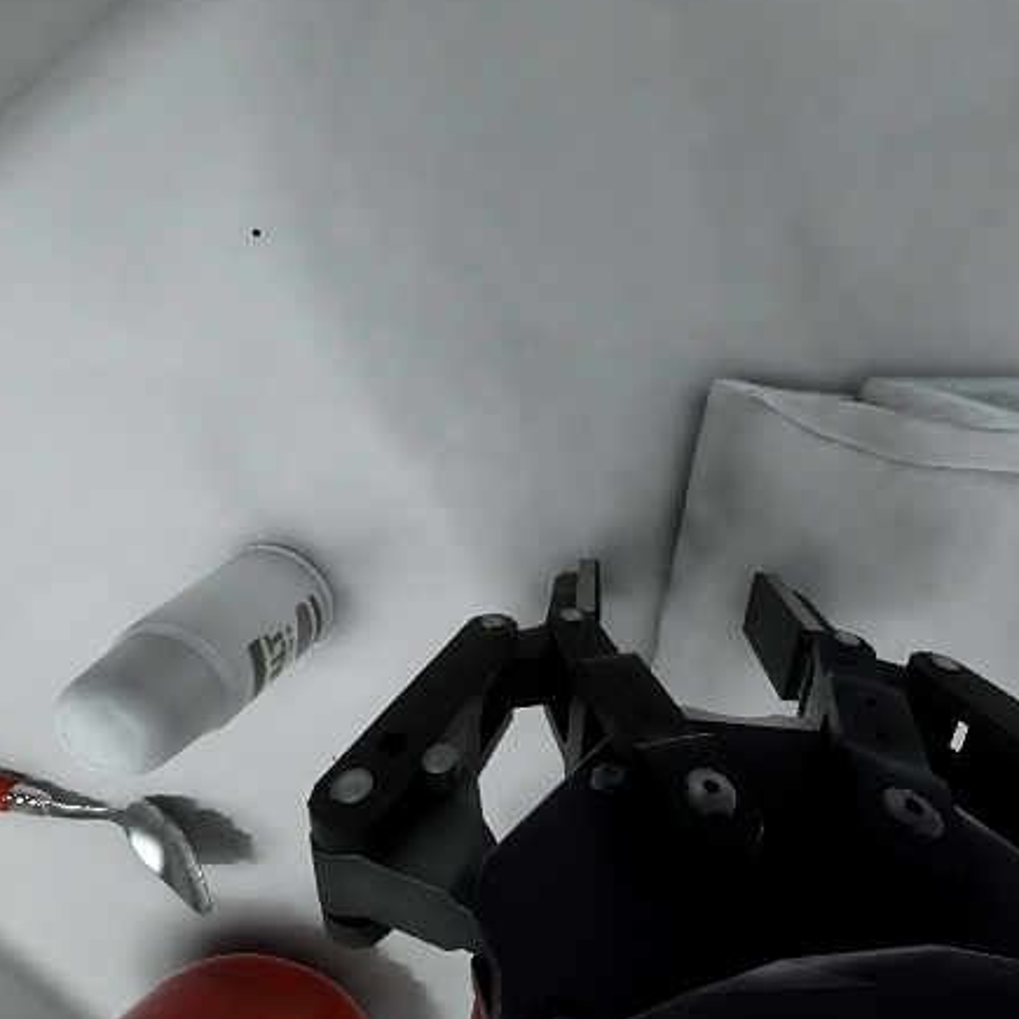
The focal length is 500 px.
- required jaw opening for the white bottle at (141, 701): 3.6 cm
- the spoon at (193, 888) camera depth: 21.7 cm
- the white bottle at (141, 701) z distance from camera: 11.5 cm
